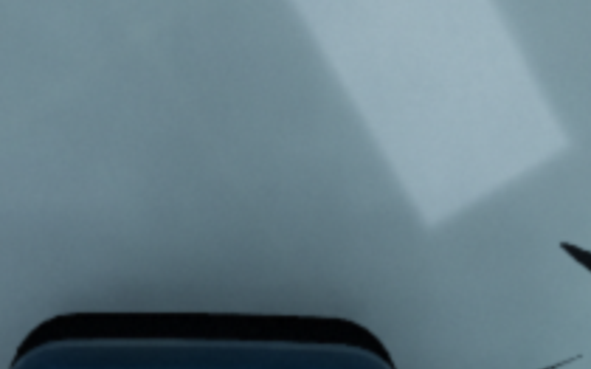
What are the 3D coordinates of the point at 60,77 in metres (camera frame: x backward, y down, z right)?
(-0.155, -0.014, -0.032)

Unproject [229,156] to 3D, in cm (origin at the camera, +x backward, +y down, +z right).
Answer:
(-15.9, -0.4, -0.9)

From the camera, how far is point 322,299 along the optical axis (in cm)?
16.5

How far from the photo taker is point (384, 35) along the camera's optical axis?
0.157m

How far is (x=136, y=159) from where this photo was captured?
0.518ft

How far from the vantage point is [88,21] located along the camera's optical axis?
15.3 cm

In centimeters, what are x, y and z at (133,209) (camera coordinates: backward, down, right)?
(-16.0, 0.3, -2.3)

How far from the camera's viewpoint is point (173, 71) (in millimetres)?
156

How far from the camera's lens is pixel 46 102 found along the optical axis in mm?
155

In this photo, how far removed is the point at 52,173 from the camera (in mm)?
157

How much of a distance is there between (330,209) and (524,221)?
0.089 ft

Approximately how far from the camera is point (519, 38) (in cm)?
15.9

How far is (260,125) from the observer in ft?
0.519
